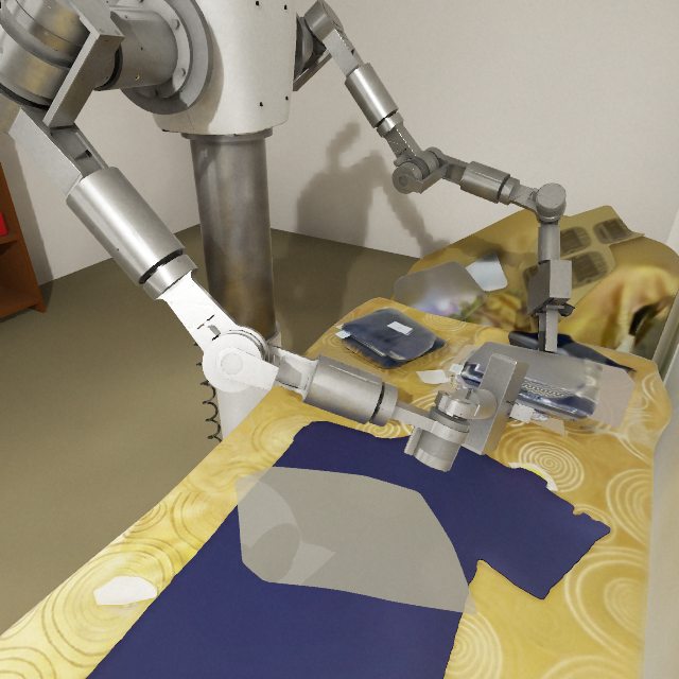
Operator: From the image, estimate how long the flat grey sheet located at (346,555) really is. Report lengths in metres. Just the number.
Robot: 0.32
